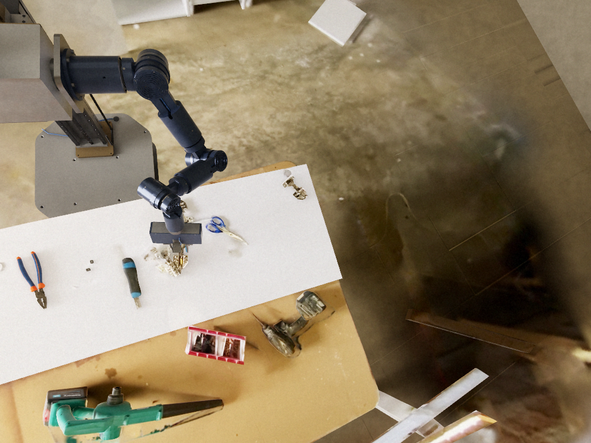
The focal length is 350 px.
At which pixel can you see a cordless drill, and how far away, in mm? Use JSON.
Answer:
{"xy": [306, 305], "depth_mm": 1302}

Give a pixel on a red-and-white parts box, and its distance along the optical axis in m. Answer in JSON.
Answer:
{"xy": [217, 345], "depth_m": 1.212}

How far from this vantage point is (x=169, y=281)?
1281 millimetres

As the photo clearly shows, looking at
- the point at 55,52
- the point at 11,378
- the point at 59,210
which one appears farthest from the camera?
the point at 59,210

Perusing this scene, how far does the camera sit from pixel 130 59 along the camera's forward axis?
1004mm

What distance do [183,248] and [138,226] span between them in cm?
18.4

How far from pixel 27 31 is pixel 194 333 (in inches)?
39.85

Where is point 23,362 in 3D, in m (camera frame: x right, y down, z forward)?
(-0.878, 0.456, 1.131)

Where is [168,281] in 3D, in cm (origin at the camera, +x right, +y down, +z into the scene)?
(-46.3, 22.1, 128.0)

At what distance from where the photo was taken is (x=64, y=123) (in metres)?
1.53

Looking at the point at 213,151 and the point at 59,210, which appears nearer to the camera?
the point at 213,151

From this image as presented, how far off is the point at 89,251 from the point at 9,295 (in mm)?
274

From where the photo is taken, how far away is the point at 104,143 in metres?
1.71

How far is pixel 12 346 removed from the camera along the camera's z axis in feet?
3.73

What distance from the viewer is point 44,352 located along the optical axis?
114.9cm

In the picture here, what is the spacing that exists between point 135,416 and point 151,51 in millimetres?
1101

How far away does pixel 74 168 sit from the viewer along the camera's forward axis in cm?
171.5

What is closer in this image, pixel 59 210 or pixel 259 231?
pixel 259 231

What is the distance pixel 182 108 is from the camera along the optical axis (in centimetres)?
107.7
